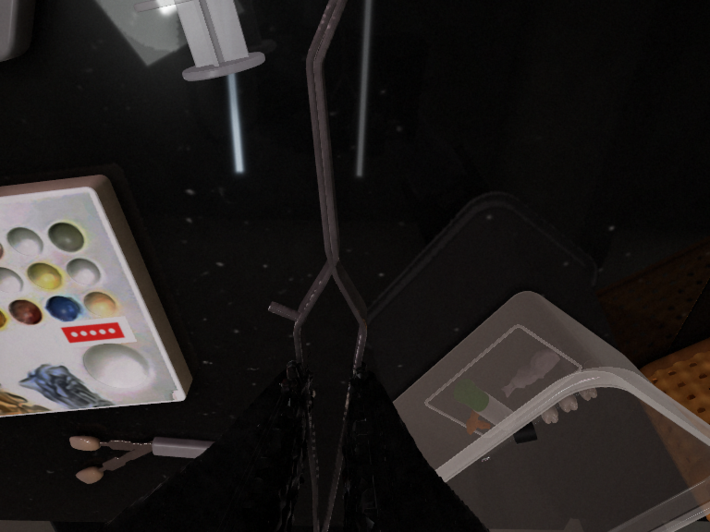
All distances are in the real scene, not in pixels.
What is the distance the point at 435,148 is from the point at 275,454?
0.112m

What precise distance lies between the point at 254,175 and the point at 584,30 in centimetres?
10.3

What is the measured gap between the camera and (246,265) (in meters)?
0.171

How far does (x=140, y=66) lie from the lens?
0.136m

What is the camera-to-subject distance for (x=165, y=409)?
0.211 meters

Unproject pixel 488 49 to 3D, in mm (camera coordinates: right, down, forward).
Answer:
(37, -60, 134)

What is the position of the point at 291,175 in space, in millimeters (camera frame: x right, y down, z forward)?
(-20, -29, 153)

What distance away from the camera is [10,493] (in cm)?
24.3

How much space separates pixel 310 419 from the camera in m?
0.096

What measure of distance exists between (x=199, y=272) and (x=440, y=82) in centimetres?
10.3

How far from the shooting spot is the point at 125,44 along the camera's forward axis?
133 millimetres

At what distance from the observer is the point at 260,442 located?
6.2cm

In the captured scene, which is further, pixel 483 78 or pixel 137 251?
pixel 137 251

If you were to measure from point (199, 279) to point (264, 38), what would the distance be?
8.5 cm

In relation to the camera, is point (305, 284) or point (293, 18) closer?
point (293, 18)

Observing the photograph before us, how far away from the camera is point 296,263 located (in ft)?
0.561
